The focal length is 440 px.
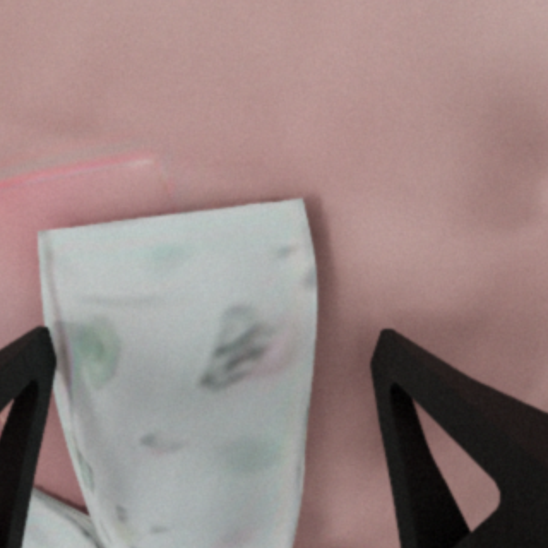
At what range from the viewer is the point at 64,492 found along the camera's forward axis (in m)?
0.143

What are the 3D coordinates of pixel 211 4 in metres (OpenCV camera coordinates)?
(-0.014, -0.068, 0.094)

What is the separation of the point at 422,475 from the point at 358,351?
45mm

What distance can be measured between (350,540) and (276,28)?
0.196 meters

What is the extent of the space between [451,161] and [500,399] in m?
0.069

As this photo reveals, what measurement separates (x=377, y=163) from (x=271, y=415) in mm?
72

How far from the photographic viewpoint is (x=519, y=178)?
0.120 metres

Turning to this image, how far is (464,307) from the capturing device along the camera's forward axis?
0.433ft

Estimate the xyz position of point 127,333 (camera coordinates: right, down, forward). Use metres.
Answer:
(-0.036, 0.015, 0.103)

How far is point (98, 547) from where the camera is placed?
5.35 inches

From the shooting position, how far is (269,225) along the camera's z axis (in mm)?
103

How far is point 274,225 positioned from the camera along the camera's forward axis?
10.3cm

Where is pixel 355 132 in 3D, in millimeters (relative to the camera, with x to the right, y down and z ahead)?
(22, -37, 109)

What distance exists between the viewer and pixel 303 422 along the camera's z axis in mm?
116

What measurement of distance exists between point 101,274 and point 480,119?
113mm

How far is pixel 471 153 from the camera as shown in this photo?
11.5 centimetres

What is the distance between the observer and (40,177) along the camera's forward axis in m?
0.103
